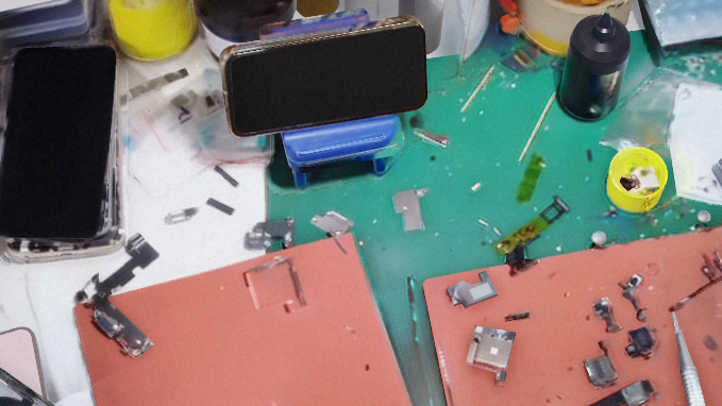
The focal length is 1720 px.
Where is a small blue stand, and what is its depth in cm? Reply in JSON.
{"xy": [342, 135], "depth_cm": 116.8}
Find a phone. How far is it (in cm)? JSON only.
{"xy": [267, 98], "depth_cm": 114.6}
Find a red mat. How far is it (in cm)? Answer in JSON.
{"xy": [572, 317], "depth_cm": 115.7}
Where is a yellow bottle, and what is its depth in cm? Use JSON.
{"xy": [162, 6], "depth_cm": 119.9}
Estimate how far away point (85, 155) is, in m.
1.18
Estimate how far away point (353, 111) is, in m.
1.17
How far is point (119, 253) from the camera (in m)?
1.16
